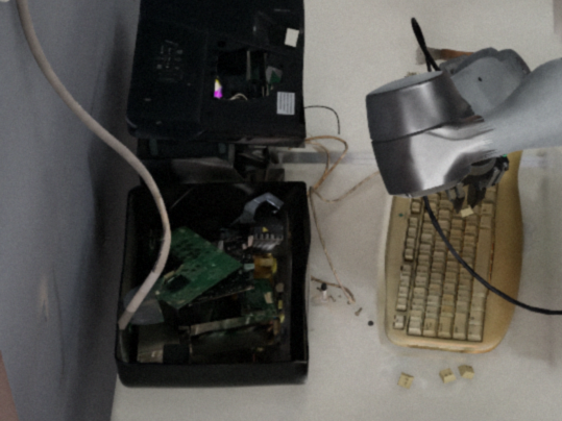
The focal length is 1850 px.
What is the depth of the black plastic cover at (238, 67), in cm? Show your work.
Physical span: about 22.8 cm
Endpoints: (133, 61), (303, 71)
Span in pixels = sqrt((303 - 133)^2 + (71 - 61)^2) = 170 px
Depth = focal length * physical span / span in pixels = 1850 * 22.8 / 170 = 248.1 cm
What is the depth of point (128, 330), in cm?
237.9
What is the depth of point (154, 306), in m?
2.32
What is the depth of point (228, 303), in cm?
240.2
